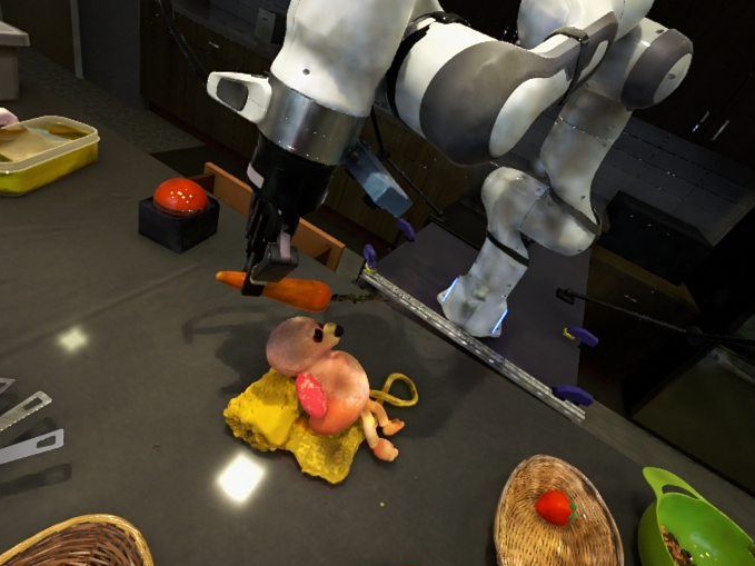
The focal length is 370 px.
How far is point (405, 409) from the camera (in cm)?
61.0
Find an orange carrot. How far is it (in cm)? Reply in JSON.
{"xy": [317, 298], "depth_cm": 45.0}
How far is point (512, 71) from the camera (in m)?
0.272
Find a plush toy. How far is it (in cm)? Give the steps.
Location: (344, 397)
Edges: (305, 411), (365, 373)
Size in pixels = sqrt((365 - 305)**2 + (411 - 373)**2) = 71 px
Real size ~ 9.2 cm
Distance = focal length * real size / size in pixels = 370 * 9.2 / 71 = 47.9 cm
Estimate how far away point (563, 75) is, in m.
0.328
